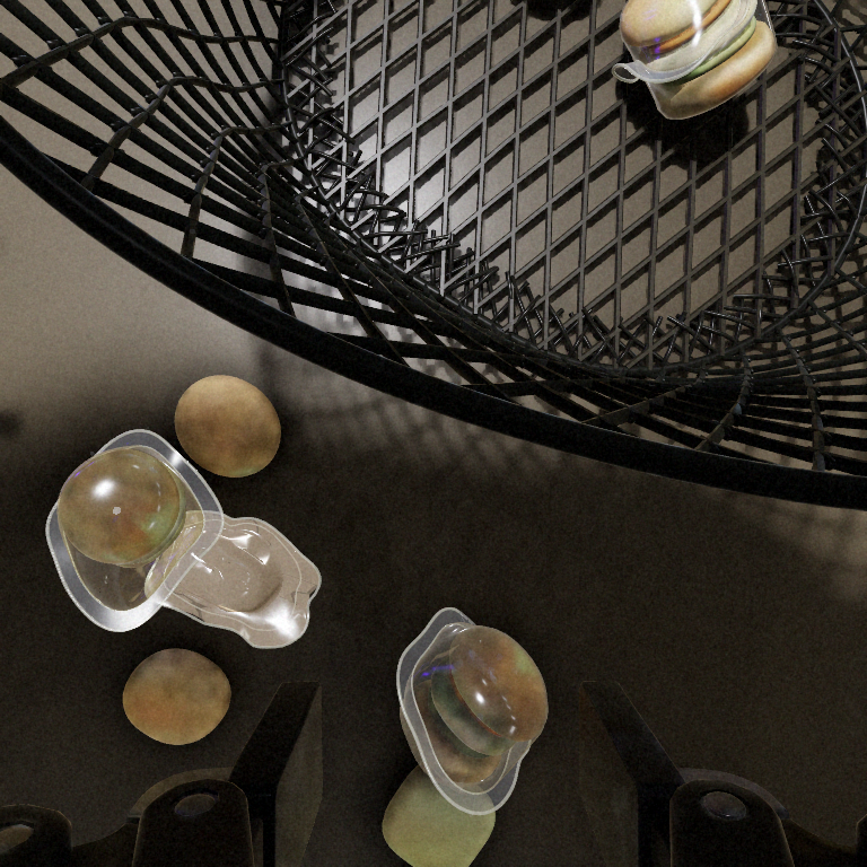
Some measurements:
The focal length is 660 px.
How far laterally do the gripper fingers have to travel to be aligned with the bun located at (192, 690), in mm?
The sideways correction needed to align the end effector with the bun located at (192, 690) is 59mm to the left.
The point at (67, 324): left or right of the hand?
In this image, the point at (67, 324) sits on the gripper's left.
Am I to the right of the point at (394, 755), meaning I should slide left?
Yep.
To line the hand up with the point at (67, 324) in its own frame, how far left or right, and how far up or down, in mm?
The sideways and vertical offset from the gripper's axis to the point at (67, 324) is 95mm to the left and 83mm up.
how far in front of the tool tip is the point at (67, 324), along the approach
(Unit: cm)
To be level with the point at (67, 324), the gripper must still advance 4cm.
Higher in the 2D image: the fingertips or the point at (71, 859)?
In the 2D image, the fingertips appear higher than the point at (71, 859).
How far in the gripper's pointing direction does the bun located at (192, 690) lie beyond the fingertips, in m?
Along the gripper's pointing direction, the bun located at (192, 690) lies ahead of the fingertips by 0.03m.
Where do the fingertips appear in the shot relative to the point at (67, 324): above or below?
In the shot, the fingertips are below the point at (67, 324).
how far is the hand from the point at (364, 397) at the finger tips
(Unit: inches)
The point at (364, 397) lies roughly 3in from the fingertips.
